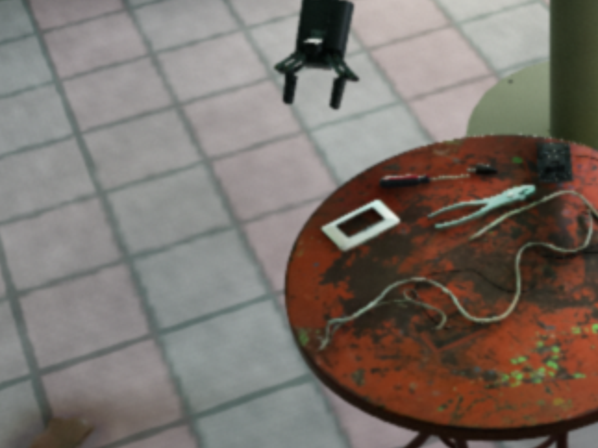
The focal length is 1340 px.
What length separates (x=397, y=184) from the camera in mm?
2363

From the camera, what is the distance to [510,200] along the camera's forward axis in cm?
228.9

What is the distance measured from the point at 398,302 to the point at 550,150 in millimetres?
440

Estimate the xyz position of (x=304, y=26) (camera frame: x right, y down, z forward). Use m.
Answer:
(0.011, -0.362, 2.485)

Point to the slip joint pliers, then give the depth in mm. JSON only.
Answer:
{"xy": [526, 189], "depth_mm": 2309}

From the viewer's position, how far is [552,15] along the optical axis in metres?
2.749

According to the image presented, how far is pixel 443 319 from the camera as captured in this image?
6.819ft

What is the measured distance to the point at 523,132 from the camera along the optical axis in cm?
305.7

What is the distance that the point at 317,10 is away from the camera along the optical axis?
248.1cm

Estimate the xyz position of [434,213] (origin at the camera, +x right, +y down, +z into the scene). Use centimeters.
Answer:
(23.2, -1.8, 229.8)

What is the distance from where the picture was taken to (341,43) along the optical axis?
2.466m

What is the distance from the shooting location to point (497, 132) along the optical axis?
3.068 m
